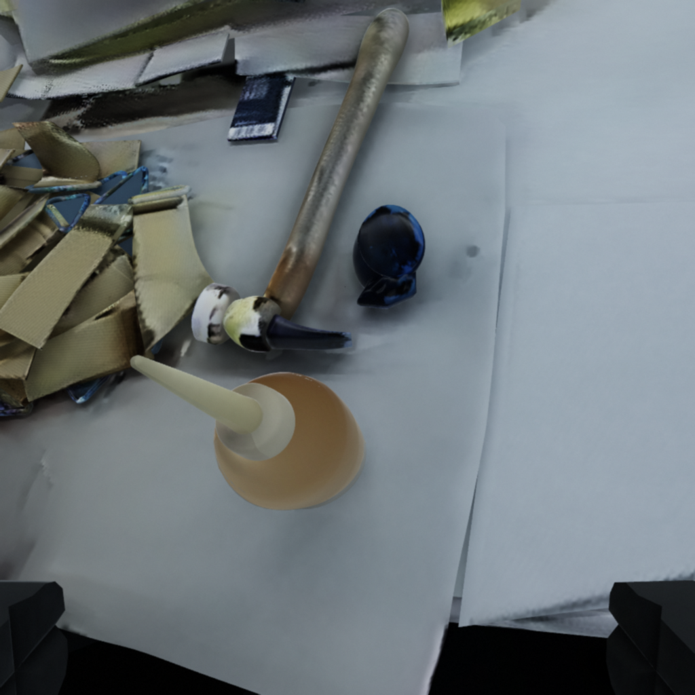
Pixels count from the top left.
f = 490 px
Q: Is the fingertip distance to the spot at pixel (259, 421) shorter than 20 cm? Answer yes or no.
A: Yes.
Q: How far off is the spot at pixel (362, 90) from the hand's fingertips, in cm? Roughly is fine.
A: It measures 35 cm.
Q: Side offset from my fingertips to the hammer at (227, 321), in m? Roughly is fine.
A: Best guess: 0.07 m to the left.
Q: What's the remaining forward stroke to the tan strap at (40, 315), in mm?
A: Something like 256 mm.
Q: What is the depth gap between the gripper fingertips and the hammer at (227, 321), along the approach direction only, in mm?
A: Estimated 234 mm.
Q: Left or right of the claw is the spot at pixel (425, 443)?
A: Right, as far as I can tell.
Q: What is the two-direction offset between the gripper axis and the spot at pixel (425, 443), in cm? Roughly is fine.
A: It's 5 cm to the right and 4 cm down.
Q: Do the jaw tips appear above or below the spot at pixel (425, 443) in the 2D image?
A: The jaw tips appear below the spot at pixel (425, 443) in the 2D image.
